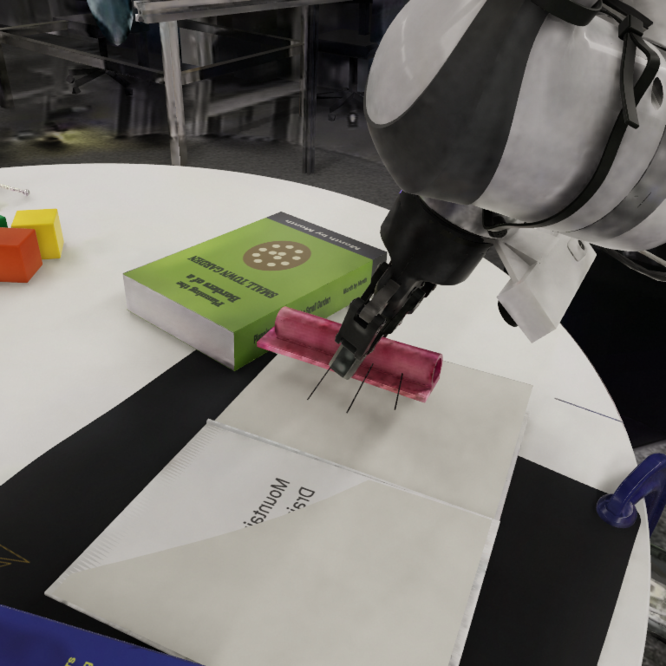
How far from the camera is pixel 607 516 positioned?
51.9cm

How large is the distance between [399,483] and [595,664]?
0.169 m

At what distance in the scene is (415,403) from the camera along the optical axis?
57.6 cm

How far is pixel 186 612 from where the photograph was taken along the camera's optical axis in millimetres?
386

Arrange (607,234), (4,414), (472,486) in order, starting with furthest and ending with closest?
(4,414) → (472,486) → (607,234)

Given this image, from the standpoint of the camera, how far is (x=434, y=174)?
0.279 meters

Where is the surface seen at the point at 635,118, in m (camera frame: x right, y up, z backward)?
(0.113, 0.081, -0.249)

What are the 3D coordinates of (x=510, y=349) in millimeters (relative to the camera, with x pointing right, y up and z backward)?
(193, -18, -723)

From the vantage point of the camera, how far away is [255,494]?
47.1 cm

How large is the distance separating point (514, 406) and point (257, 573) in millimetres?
280

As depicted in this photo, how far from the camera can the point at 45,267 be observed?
0.833m

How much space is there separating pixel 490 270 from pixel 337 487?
0.488 m

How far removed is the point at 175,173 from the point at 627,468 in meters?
0.858

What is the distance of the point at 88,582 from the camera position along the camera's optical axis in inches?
15.76

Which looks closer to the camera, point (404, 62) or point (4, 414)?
point (404, 62)

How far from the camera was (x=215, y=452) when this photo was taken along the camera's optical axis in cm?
50.7

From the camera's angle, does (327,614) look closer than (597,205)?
No
